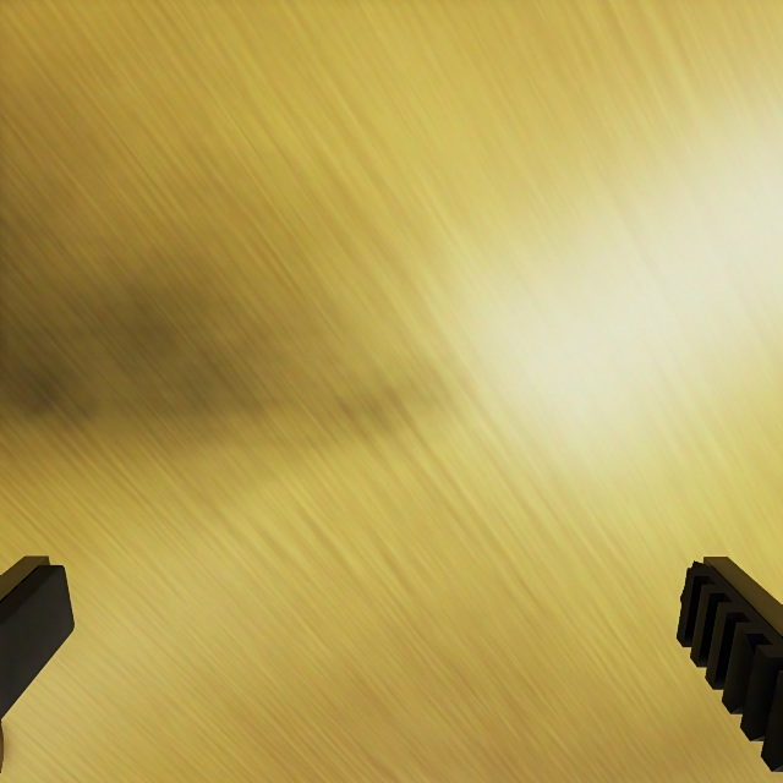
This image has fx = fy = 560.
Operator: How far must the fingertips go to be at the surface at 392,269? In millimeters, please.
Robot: 81
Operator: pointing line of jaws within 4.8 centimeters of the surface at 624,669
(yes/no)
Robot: no
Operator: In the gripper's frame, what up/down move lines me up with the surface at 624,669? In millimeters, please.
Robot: down 78
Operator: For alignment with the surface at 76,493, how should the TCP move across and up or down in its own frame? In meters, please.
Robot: left 0.083 / down 0.015
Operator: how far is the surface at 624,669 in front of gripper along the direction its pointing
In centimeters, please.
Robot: 7.2
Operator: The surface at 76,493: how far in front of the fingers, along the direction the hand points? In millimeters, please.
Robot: 66
